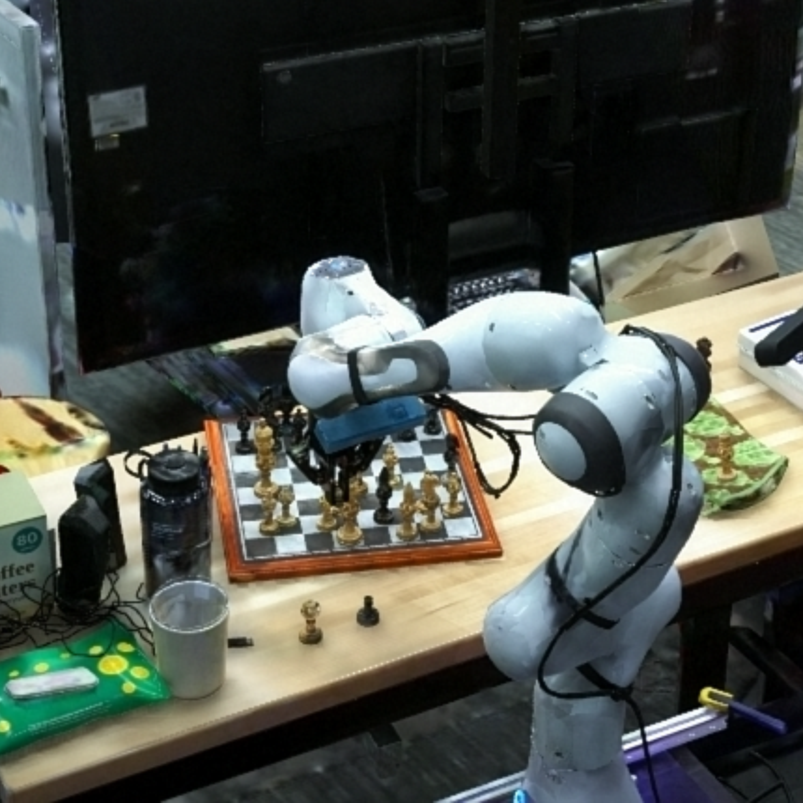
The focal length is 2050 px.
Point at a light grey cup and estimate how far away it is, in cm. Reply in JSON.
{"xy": [197, 671], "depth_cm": 252.1}
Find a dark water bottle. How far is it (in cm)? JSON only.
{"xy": [163, 536], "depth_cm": 264.5}
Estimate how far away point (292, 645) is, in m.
2.652
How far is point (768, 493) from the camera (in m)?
2.973
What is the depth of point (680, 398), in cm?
212.7
